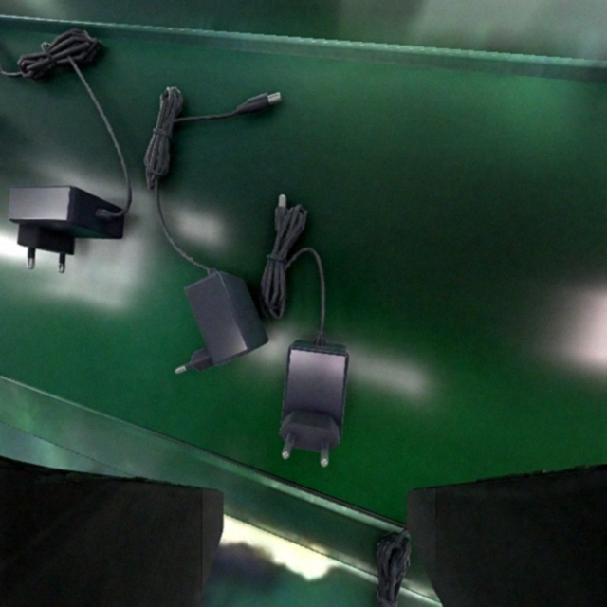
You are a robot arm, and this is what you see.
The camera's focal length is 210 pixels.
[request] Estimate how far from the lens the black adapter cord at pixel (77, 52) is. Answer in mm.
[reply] 182 millimetres or so.
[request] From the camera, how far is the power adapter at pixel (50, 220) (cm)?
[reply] Close to 14.8 centimetres.
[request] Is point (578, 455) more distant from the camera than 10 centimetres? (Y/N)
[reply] Y
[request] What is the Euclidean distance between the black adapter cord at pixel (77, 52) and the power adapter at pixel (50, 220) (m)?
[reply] My estimate is 0.160 metres.
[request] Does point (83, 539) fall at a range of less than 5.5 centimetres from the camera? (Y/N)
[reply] Y
